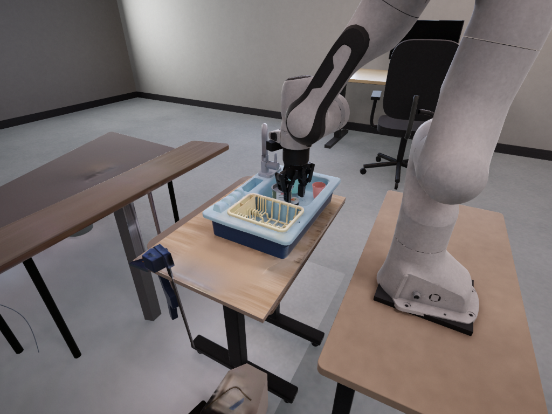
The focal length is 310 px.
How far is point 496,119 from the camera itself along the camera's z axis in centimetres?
49.7

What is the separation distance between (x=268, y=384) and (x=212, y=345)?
0.945 ft

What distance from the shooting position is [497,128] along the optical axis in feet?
1.649

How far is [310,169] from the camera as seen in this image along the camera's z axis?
932 millimetres

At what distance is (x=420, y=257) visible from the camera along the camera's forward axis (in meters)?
0.661

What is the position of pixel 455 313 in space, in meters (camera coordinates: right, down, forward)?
(0.389, 0.231, 0.683)

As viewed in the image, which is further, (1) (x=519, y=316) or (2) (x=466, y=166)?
(1) (x=519, y=316)

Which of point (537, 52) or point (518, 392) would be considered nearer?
point (537, 52)

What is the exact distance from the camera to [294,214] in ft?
2.906

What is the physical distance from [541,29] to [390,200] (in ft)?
2.421

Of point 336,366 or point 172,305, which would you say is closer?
point 336,366

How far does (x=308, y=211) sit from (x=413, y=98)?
1893 mm

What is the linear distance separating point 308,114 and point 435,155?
10.59 inches

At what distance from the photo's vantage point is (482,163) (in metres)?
0.486

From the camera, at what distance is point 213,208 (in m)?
0.863

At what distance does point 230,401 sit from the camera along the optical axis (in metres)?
0.988

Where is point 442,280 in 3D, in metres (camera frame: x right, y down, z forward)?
(0.352, 0.154, 0.664)
